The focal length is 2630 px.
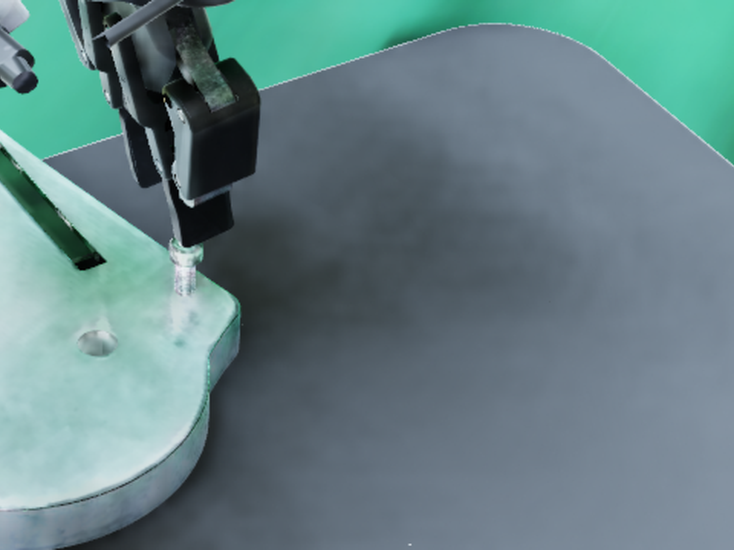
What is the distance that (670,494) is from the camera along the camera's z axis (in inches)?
38.76

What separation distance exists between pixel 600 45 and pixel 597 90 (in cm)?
6.2

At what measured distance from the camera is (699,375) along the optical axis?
3.408ft

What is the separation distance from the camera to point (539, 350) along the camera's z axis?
3.425 feet

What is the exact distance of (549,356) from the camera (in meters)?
1.042

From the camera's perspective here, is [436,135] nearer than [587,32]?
Yes

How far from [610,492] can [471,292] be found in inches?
4.88

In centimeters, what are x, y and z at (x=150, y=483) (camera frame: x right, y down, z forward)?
(-7.8, 7.5, 95.0)

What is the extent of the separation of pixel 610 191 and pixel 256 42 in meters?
0.196

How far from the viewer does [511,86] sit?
3.889ft

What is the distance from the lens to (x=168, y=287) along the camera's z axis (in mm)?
1026

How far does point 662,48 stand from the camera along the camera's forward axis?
124.3cm

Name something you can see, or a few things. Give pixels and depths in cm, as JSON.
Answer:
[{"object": "bolt", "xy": [184, 265], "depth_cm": 100.9}]

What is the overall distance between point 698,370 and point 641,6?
248mm

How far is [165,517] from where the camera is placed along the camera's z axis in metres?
0.958

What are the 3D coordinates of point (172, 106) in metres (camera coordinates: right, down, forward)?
(-0.066, -0.058, 0.897)

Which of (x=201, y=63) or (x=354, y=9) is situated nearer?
(x=201, y=63)

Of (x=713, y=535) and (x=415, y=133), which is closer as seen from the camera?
(x=713, y=535)
